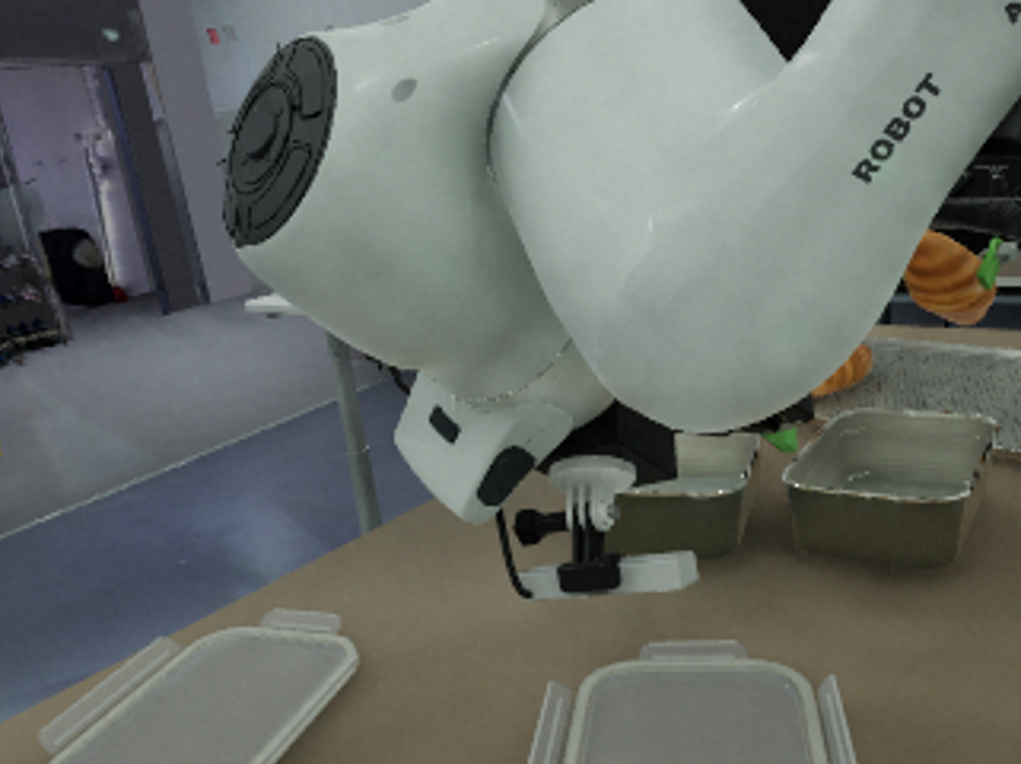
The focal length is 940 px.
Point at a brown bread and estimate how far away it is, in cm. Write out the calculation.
Pixel: (958, 297)
Edge pixels: (935, 313), (966, 250)
Size in the image = √((966 − 935)² + (313 − 250)²) = 70 px
Physical size ≈ 6.3 cm
Distance from the camera = focal length × physical size / size in the image = 940 × 6.3 / 70 = 84.6 cm
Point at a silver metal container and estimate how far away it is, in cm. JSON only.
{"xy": [901, 485], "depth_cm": 79.6}
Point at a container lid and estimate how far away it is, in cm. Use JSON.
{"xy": [173, 708], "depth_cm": 59.9}
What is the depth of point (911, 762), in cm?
48.2
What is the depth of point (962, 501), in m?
0.64
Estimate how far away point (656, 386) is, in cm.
25.3
